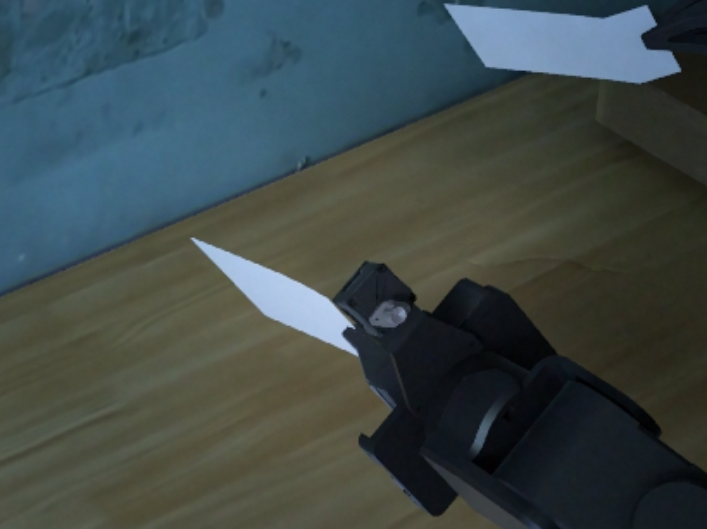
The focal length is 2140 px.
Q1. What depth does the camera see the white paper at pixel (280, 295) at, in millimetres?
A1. 1161 mm

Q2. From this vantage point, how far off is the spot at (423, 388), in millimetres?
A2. 1014 mm

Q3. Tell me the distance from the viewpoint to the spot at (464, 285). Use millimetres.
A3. 1043 mm

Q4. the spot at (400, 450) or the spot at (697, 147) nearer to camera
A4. the spot at (400, 450)

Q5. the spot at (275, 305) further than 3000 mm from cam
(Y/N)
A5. N

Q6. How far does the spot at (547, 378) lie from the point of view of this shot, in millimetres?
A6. 993 mm

